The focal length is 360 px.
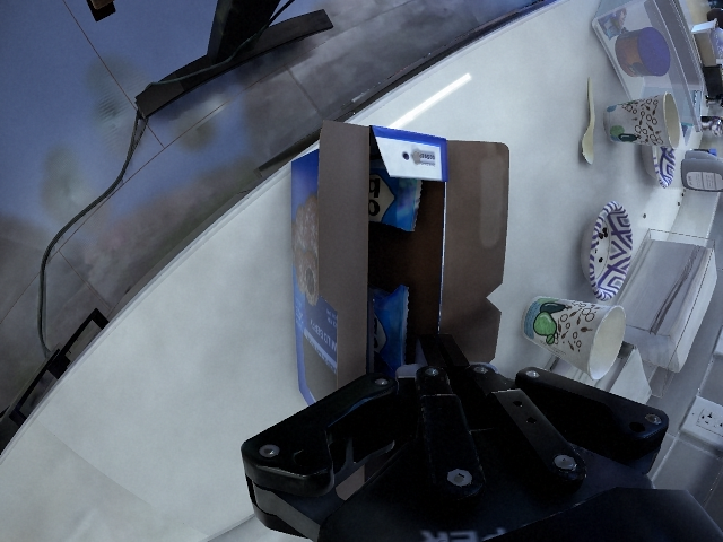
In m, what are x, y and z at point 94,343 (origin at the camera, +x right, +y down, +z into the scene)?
(-0.209, 0.057, 0.225)

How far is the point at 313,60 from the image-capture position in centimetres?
106.5

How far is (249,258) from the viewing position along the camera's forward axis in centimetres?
27.0

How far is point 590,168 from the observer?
1.456 feet

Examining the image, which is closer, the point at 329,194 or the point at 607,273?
the point at 329,194

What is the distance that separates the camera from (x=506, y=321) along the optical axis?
40.9 cm

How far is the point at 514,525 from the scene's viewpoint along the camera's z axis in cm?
5.6

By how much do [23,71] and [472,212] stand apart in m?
1.353

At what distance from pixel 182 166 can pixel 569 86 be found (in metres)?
1.002

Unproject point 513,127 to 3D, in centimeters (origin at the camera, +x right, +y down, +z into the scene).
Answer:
(17.2, -16.3, 36.2)

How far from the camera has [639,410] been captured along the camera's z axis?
8.4cm

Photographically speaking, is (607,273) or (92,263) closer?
(607,273)

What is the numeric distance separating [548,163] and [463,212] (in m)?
0.315

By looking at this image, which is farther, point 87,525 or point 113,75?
point 113,75

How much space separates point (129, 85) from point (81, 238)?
0.486 metres

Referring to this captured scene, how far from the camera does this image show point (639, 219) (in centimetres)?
55.1

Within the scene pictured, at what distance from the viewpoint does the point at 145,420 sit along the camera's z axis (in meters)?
0.251
